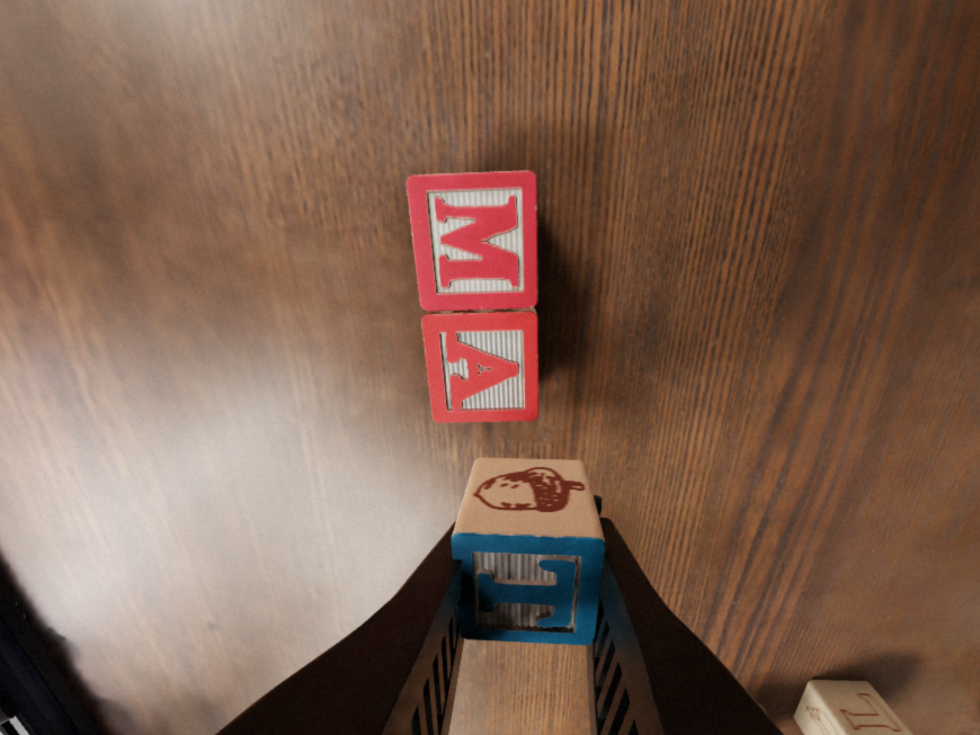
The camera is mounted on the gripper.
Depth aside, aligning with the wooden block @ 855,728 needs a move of 6 inches right and 5 inches down.
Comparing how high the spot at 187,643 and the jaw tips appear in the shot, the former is lower.
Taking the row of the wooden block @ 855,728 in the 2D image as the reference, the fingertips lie above it.
